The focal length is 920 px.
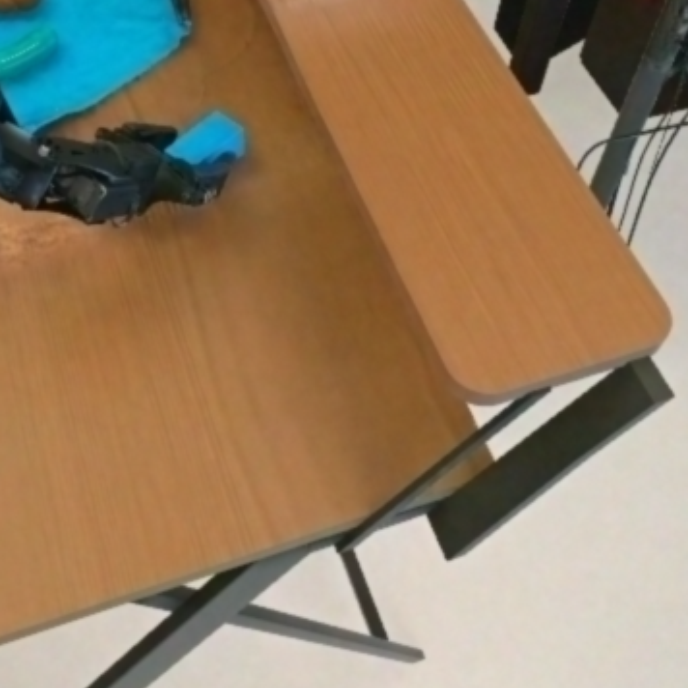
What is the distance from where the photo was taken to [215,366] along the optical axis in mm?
652

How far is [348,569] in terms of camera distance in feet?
3.935

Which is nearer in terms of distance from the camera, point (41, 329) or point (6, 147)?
point (6, 147)

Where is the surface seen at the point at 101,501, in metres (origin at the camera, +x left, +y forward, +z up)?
(0.156, 0.592, -0.101)

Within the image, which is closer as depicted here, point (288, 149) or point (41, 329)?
point (41, 329)

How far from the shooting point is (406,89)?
2.067 feet

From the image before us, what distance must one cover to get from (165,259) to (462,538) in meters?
0.303

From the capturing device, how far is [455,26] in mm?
670

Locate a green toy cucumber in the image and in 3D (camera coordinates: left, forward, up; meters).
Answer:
(45,39), at (0.257, 0.790, 0.263)

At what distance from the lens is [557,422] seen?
0.565 m

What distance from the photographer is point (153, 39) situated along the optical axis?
827 millimetres

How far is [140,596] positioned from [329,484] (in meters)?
0.138

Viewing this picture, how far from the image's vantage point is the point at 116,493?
0.596m

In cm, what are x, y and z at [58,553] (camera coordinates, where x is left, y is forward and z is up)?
(17.7, 57.2, -13.0)

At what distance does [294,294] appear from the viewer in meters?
0.691

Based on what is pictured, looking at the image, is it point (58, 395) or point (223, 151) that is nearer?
point (58, 395)

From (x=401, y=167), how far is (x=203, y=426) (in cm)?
21.8

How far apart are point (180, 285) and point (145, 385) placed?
0.292ft
